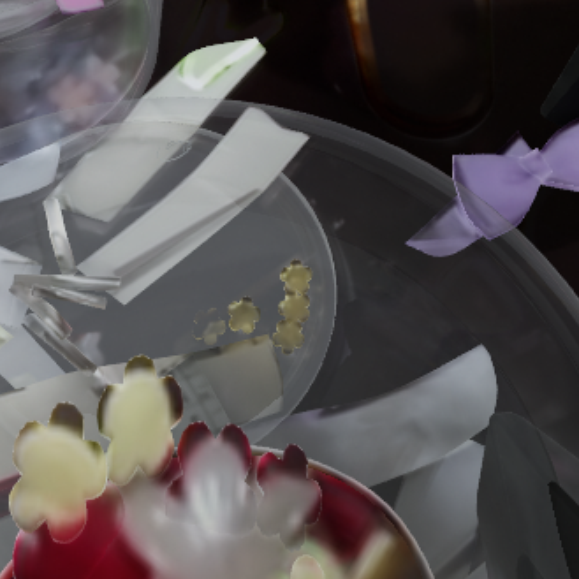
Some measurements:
> Depth reading at the spot at [498, 182]?
27.8 centimeters
> So how far is the spot at [185, 80] from the spot at [389, 562]?
27.4 centimeters
> Using depth, how far is the spot at [203, 62] from the spot at [498, 182]?
13.8 centimeters
